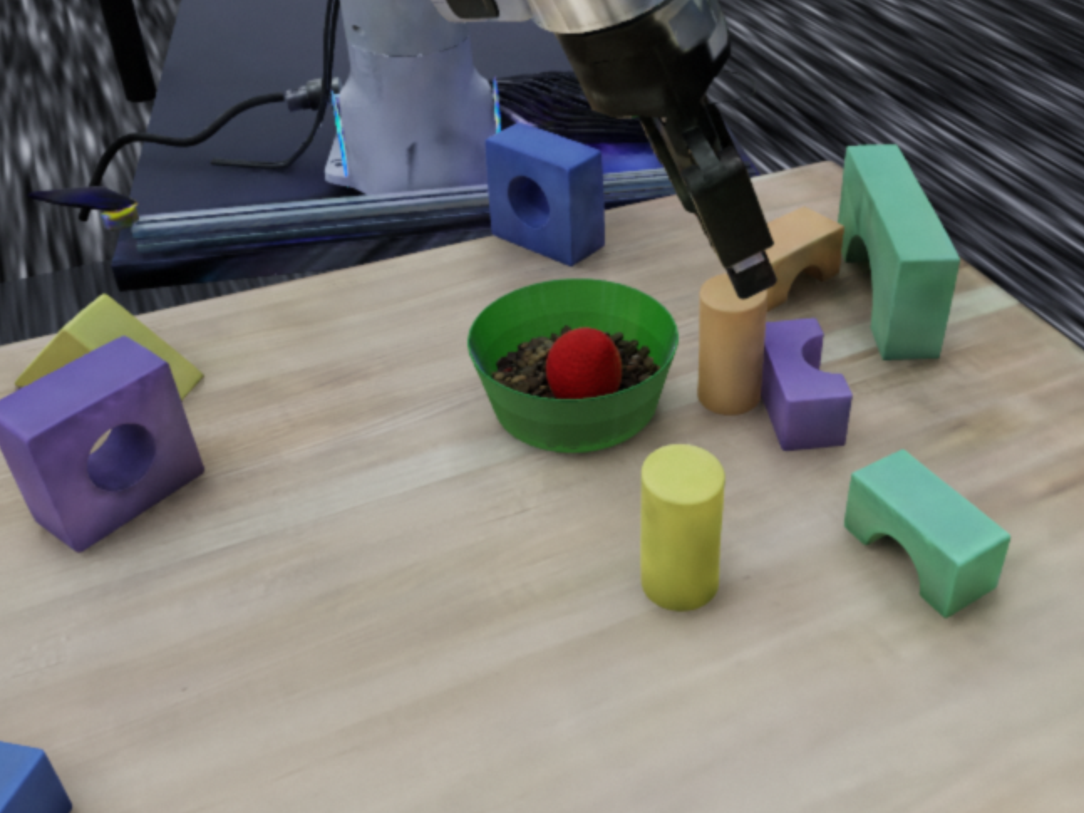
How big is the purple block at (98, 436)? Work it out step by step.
Real span ≈ 8.6 cm
Opposite edges: (63, 366), (138, 516)
Apparent span = √((138 - 63)² + (516 - 366)²) = 168 px
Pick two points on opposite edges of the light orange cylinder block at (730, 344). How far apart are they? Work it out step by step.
Real span ≈ 3.7 cm
Opposite edges: (698, 343), (763, 345)
Apparent span = √((763 - 698)² + (345 - 343)²) = 65 px
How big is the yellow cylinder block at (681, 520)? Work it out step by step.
Real span ≈ 8.3 cm
Opposite edges: (678, 611), (684, 444)
Apparent span = √((684 - 678)² + (611 - 444)²) = 167 px
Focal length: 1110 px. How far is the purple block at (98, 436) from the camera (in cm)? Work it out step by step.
Distance = focal length · real span / apparent span = 1110 · 8.6 / 168 = 56.8 cm
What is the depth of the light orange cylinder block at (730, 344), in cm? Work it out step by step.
Distance = focal length · real span / apparent span = 1110 · 3.7 / 65 = 63.2 cm
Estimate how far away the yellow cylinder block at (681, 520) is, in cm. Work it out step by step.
Distance = focal length · real span / apparent span = 1110 · 8.3 / 167 = 55.2 cm
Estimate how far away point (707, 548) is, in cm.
51.5
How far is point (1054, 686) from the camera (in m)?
0.509
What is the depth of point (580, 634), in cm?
52.5
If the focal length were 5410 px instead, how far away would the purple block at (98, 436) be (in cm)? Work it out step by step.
Distance = focal length · real span / apparent span = 5410 · 8.6 / 168 = 276.9 cm
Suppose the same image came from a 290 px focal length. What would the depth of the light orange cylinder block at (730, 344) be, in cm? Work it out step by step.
Distance = focal length · real span / apparent span = 290 · 3.7 / 65 = 16.5 cm
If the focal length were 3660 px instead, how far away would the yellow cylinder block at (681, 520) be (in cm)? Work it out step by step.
Distance = focal length · real span / apparent span = 3660 · 8.3 / 167 = 181.9 cm
